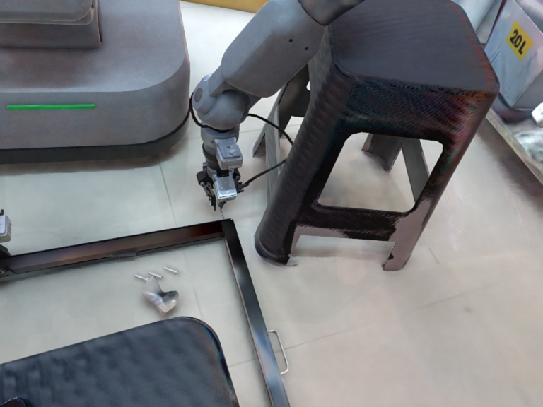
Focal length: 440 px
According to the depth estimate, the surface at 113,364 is 358 millimetres from the camera.
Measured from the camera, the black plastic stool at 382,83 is 664 millimetres away.
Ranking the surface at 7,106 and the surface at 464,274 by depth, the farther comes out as the surface at 464,274.
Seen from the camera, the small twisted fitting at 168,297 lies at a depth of 865 millimetres.
